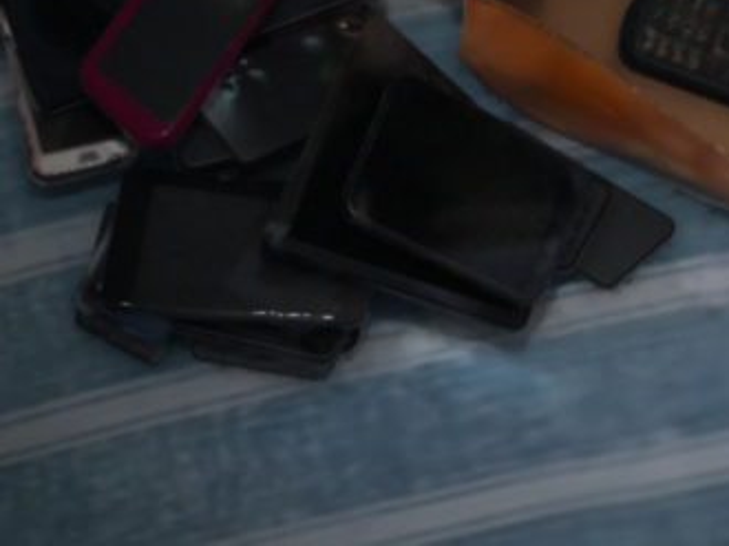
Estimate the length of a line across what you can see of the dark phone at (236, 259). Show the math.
True size: about 6.2 cm
Edge pixels: (231, 320), (243, 177)
Size in the image = sqrt((243 - 231)^2 + (320 - 177)^2) = 144 px
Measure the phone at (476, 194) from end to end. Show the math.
True size: about 9.3 cm
Edge pixels: (365, 139), (567, 240)
Size in the image = sqrt((567 - 365)^2 + (240 - 139)^2) = 226 px
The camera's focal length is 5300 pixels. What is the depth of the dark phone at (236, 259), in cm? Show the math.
Distance from the camera = focal length * true size / size in the image = 5300 * 6.2 / 144 = 228.2 cm
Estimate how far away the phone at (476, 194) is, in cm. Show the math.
Distance from the camera = focal length * true size / size in the image = 5300 * 9.3 / 226 = 218.1 cm
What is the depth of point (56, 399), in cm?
218.7
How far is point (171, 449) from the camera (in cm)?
218.4
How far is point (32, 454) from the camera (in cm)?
217.8
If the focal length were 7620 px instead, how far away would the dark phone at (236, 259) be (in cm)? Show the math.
Distance from the camera = focal length * true size / size in the image = 7620 * 6.2 / 144 = 328.1 cm
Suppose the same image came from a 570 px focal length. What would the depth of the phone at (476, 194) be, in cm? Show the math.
Distance from the camera = focal length * true size / size in the image = 570 * 9.3 / 226 = 23.5 cm
